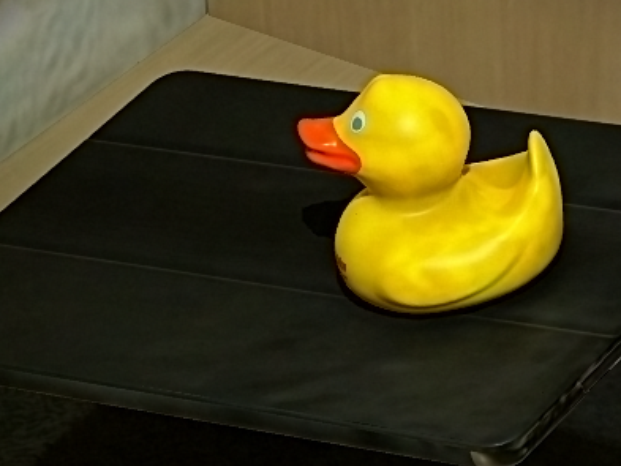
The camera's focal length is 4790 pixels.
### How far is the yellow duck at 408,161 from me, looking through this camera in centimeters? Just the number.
142

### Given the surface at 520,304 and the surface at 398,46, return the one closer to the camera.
surface at 520,304

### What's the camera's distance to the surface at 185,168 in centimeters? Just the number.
156

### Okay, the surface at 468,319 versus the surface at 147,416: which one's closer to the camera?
surface at 468,319

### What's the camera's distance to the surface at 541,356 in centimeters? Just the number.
140

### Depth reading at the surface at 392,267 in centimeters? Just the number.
143

